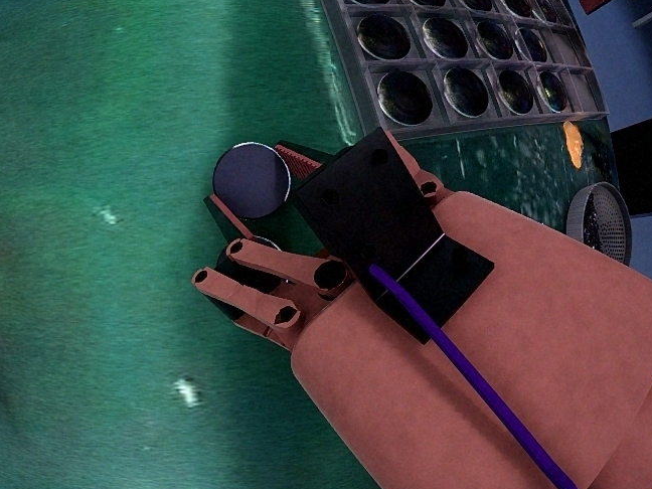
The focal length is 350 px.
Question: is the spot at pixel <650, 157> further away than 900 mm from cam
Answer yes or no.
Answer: no

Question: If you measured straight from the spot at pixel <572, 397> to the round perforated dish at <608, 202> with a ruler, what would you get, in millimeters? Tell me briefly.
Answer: Best guess: 350 mm.

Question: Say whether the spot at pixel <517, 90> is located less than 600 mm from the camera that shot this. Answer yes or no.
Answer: yes

